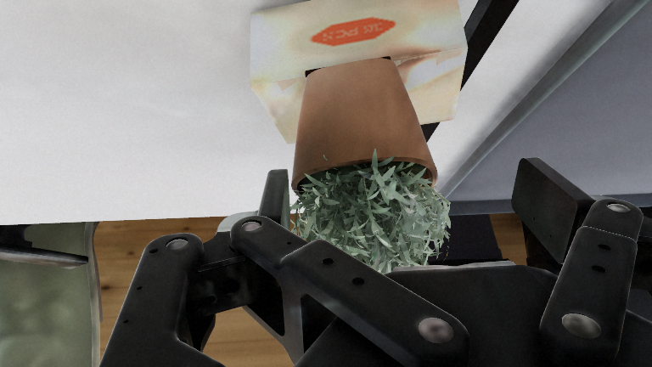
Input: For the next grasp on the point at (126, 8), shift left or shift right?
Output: Left.
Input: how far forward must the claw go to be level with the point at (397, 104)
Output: 67 mm.
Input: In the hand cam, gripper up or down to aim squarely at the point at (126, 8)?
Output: Up.
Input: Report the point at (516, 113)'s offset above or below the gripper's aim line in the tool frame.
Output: Down by 50 mm.
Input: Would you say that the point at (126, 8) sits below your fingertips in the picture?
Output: No.
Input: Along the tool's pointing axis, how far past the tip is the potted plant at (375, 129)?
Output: 54 mm.
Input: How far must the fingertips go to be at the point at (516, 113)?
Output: 287 mm.
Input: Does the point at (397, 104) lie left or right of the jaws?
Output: Right.
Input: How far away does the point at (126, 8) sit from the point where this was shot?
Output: 282 mm.
